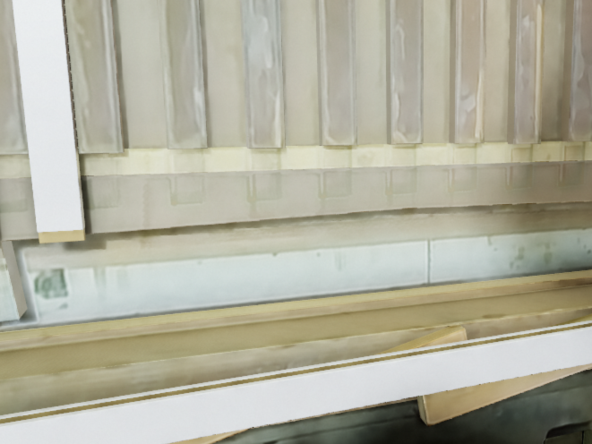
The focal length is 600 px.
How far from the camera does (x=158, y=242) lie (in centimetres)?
40.8

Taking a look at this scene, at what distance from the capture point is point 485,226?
17.72 inches

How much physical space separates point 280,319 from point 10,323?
0.528ft

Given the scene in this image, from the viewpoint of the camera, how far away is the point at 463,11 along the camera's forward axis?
0.388m

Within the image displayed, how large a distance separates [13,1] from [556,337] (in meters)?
0.352

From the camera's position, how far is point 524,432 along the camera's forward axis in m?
0.426

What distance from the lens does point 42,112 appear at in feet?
1.158

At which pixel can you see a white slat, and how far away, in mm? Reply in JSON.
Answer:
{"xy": [45, 86], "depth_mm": 351}

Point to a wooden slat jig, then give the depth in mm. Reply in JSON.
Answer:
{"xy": [467, 79], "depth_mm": 396}

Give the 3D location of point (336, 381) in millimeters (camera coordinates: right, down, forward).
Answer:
(22, 85, 322)

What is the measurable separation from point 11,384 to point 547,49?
1.273 feet

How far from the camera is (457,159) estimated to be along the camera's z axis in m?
0.412

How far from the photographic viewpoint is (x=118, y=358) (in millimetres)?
338

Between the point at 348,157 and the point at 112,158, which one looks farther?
the point at 348,157

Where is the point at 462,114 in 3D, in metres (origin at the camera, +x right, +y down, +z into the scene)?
(0.114, -0.074, 0.399)

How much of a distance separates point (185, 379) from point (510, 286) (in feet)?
0.757

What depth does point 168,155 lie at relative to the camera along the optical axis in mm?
378

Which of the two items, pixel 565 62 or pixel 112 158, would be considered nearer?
pixel 112 158
